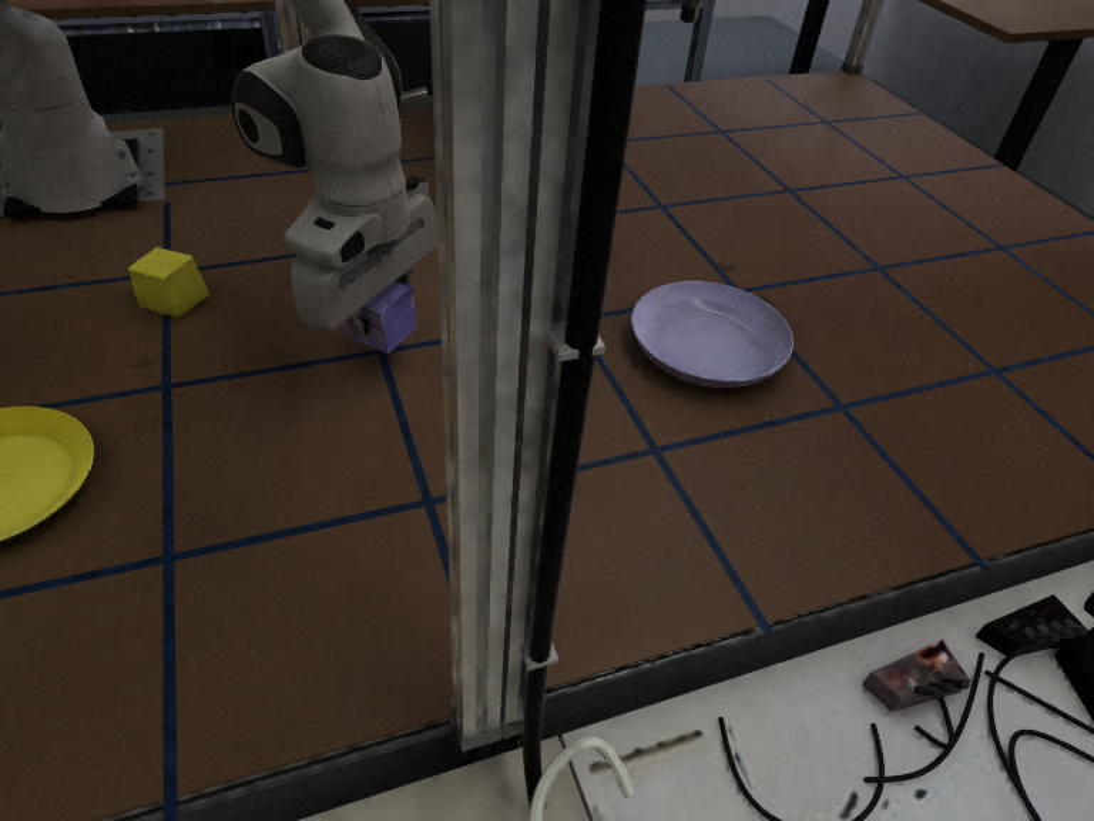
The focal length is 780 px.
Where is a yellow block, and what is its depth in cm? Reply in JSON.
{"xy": [151, 284], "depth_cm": 94.9}
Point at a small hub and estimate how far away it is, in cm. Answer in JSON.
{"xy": [893, 689], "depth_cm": 72.2}
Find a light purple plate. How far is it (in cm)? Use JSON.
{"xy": [722, 324], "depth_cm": 103.7}
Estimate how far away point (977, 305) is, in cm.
111.7
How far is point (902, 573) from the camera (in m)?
0.765
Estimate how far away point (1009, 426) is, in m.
0.932
